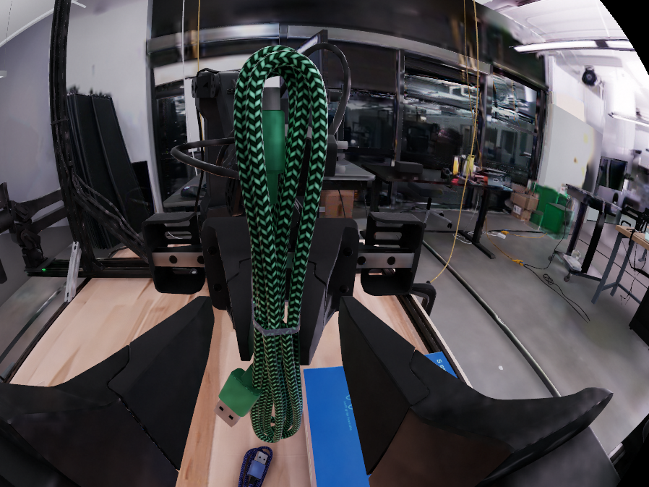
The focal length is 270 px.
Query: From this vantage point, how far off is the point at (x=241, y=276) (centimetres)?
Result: about 12.4 cm
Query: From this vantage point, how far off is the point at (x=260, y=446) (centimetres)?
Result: about 26.2 cm
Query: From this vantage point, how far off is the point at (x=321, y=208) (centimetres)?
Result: about 22.3 cm
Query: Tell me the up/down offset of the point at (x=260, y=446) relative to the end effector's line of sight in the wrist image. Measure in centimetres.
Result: 25.5 cm down
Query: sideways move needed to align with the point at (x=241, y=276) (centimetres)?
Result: 1.9 cm to the left
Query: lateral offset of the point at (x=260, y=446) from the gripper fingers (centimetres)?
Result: 3.2 cm to the left
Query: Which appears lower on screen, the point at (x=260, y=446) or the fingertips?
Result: the point at (x=260, y=446)
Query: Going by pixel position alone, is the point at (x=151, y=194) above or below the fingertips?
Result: above
